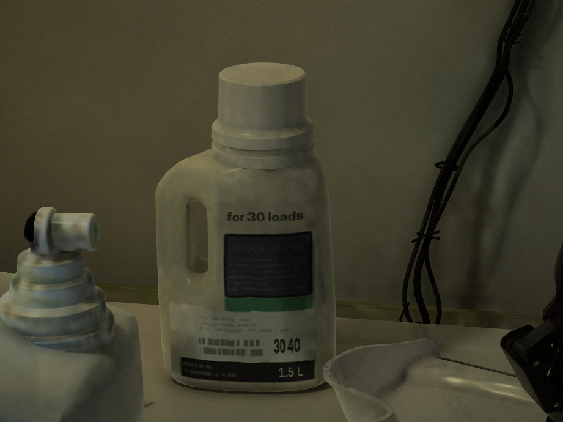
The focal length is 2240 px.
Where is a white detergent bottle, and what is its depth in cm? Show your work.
Pixel: (250, 343)
Edges: (242, 168), (250, 391)
Apparent size = √((250 - 242)² + (391 - 168)²) = 223 px
Actual size ≈ 16.2 cm
Depth = focal length × actual size / apparent size = 2240 × 16.2 / 223 = 162.7 cm
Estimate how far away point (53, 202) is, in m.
1.858
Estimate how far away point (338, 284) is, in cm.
183.1
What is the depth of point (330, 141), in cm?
179.6
